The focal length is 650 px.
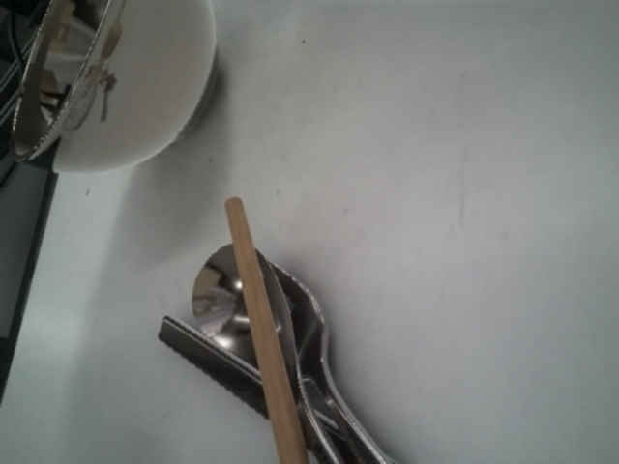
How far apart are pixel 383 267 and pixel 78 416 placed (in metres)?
0.20

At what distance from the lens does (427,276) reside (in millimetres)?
159

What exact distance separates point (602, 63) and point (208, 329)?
130 mm

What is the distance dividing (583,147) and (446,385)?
59 mm

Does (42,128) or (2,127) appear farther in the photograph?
(2,127)

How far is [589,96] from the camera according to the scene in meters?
0.14

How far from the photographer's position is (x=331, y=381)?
6.54 inches

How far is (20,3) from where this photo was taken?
0.56m

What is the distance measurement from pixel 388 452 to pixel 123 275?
0.637ft

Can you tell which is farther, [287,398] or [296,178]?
[296,178]

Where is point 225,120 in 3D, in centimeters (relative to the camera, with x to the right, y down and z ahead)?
(-3.5, -4.7, 27.3)

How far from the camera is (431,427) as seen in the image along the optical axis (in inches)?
5.68

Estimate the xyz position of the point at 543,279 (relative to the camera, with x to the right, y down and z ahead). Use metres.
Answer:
(0.048, 0.010, 0.133)

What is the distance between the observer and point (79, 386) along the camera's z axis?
0.31 m

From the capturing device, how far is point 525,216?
14.1cm

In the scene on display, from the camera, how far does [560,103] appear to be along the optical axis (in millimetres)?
143
